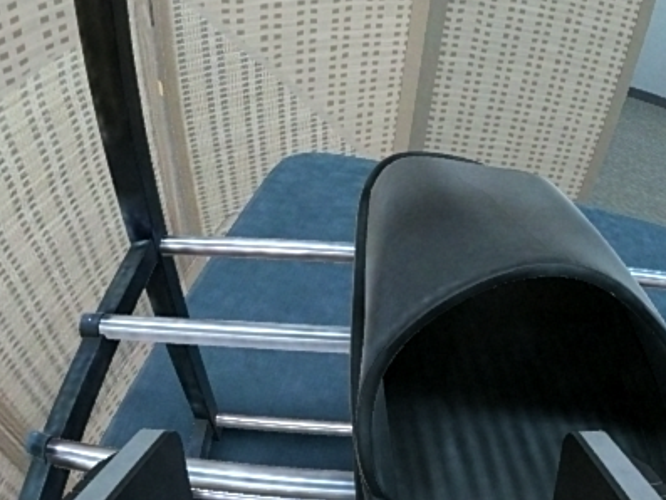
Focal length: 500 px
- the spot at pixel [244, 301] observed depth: 46.1 centimeters
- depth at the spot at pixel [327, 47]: 87.9 centimeters
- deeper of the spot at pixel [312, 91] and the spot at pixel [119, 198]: the spot at pixel [312, 91]
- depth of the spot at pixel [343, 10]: 84.2 centimeters
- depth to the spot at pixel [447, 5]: 88.7 centimeters
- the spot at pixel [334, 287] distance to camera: 47.4 centimeters
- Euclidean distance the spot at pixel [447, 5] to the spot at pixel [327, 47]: 25.0 centimeters
